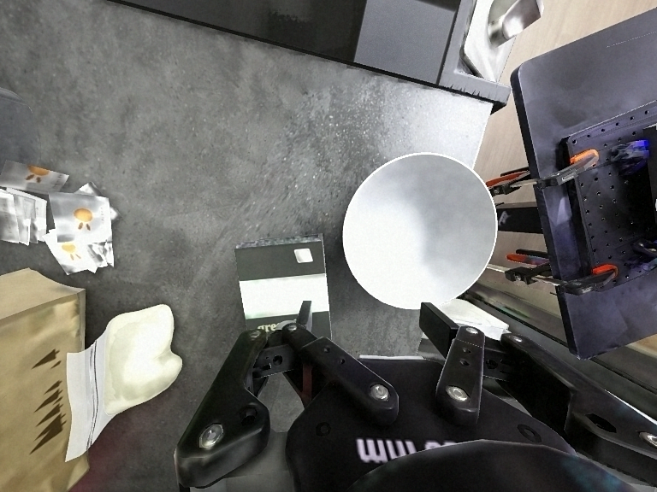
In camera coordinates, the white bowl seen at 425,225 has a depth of 27.3 centimetres.
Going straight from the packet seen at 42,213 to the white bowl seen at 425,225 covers 51.0 centimetres.
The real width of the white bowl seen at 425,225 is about 17.4 centimetres.
